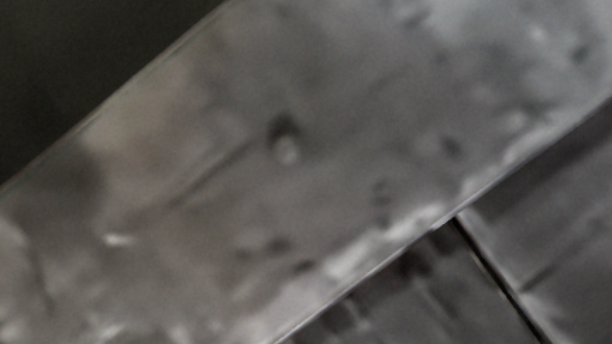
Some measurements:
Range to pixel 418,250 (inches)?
8.3 in.

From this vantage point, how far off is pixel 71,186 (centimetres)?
18.5 cm.

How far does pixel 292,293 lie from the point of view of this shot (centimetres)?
19.0 cm.

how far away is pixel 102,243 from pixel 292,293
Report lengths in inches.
1.8 in.

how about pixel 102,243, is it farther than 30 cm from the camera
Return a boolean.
False

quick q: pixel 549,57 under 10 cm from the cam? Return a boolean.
False

